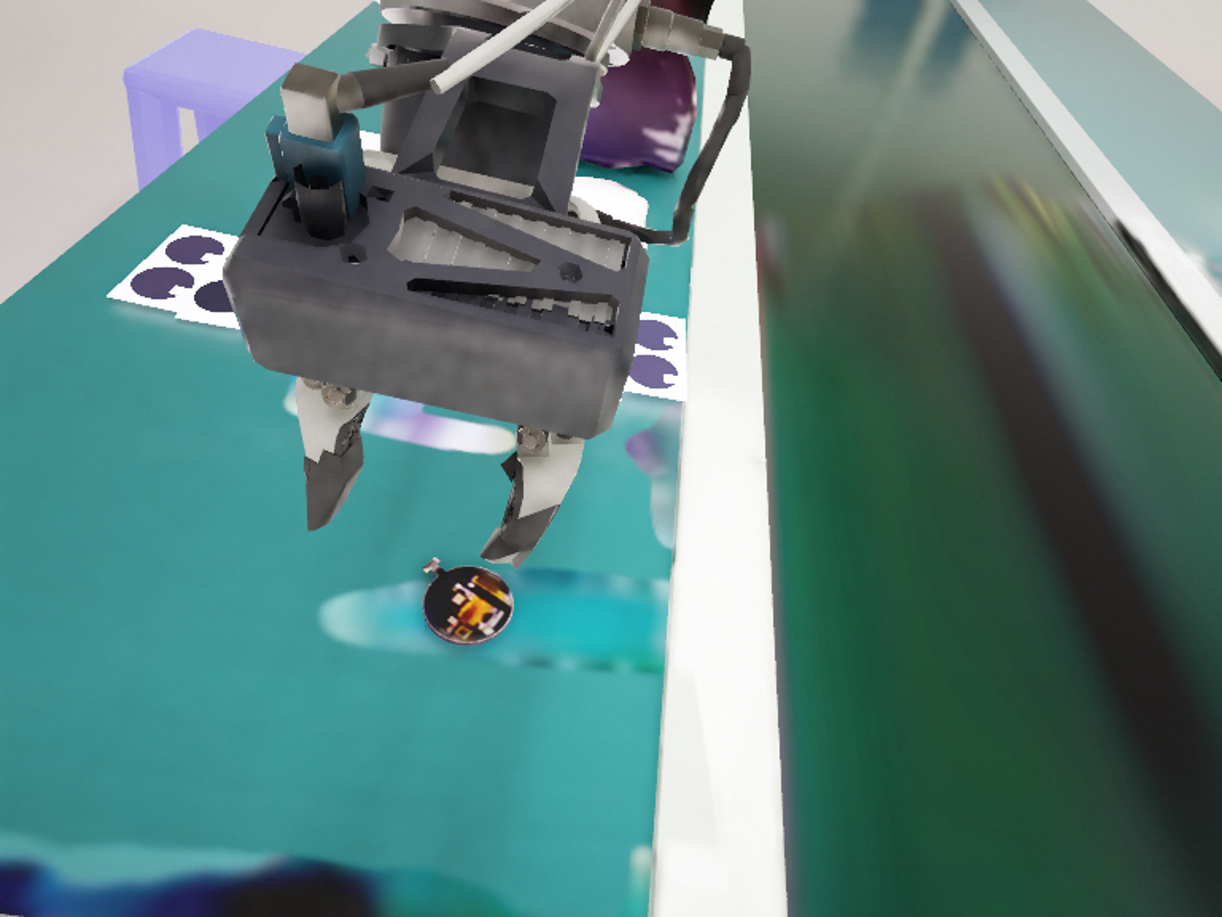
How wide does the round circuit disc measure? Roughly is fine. Around 5 cm across.
